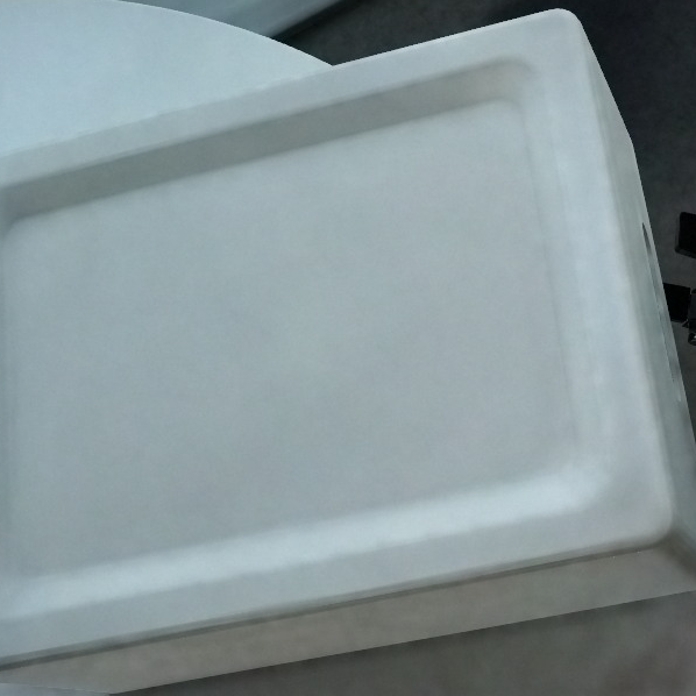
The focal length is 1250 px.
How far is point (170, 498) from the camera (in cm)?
59.2
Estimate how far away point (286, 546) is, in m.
0.567
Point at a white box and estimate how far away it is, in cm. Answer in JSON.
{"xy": [364, 375], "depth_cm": 59.0}
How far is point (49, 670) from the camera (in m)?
0.603
